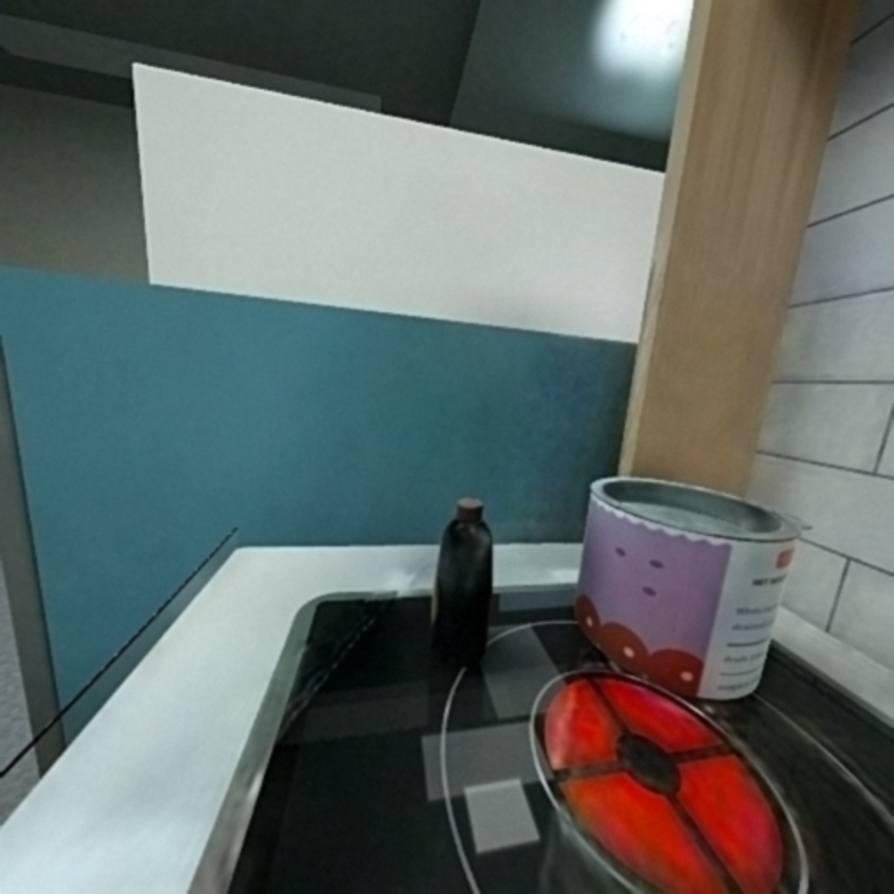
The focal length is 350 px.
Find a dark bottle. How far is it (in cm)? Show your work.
Location: (468, 603)
Edge pixels: (461, 499), (461, 667)
Size in the image = 667 − 499 = 168 px
Real size ≈ 5.5 cm
Distance = focal length × real size / size in the image = 350 × 5.5 / 168 = 11.5 cm
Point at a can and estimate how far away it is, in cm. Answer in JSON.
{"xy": [674, 547], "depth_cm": 10.7}
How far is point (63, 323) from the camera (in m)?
0.19
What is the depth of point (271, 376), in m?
0.21
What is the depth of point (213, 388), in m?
0.21
